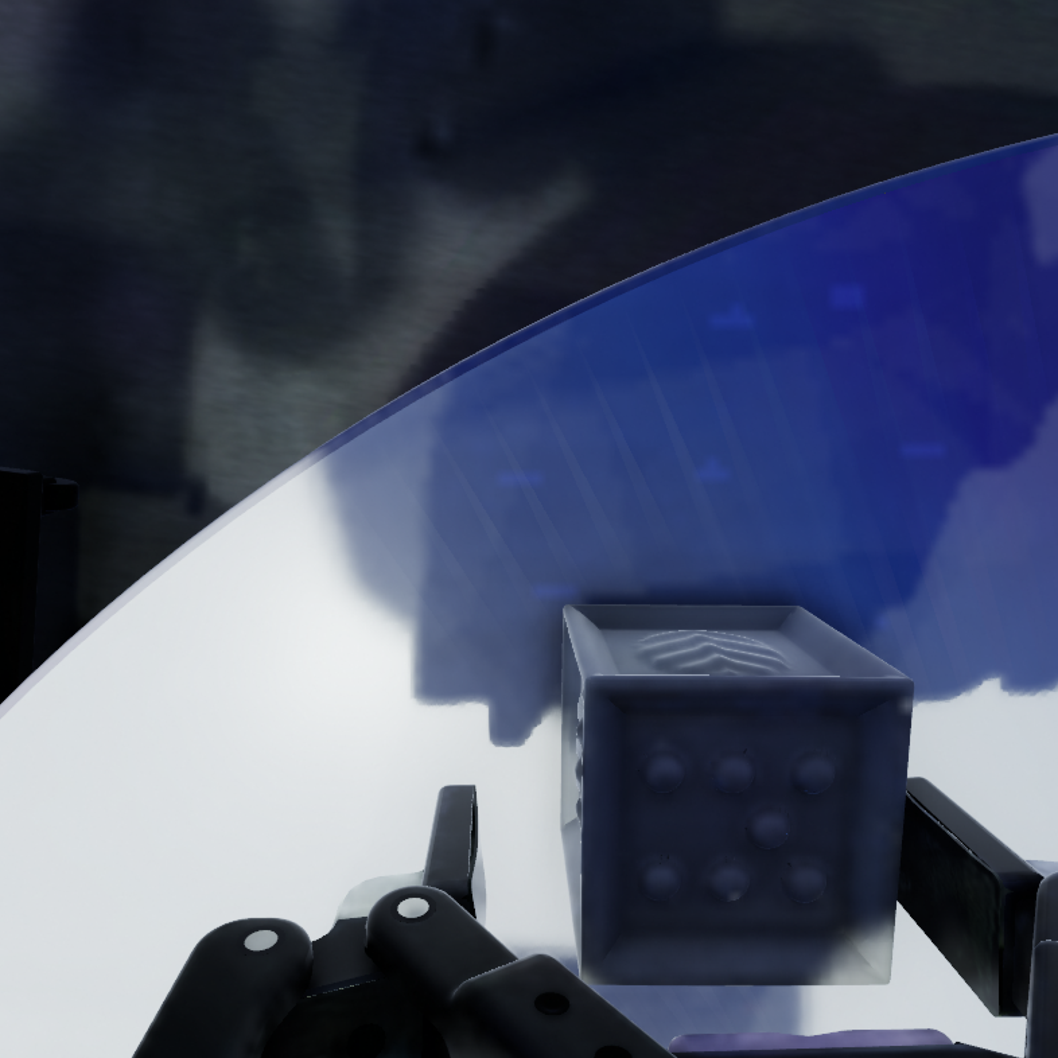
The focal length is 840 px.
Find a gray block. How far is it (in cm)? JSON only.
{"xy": [747, 866], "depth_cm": 14.5}
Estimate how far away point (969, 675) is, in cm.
19.3
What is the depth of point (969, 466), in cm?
18.6
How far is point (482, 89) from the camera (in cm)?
87.0
